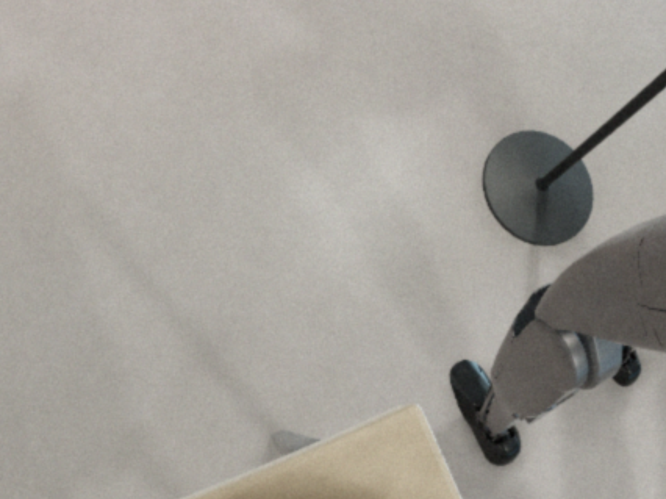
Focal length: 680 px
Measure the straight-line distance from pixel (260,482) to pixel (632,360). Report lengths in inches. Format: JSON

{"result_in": 35.9}

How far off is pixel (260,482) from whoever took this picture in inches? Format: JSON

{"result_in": 7.8}

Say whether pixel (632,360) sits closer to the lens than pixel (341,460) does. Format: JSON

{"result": false}

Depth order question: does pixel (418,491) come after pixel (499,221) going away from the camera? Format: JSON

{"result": false}

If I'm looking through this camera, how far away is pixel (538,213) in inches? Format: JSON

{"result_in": 39.6}

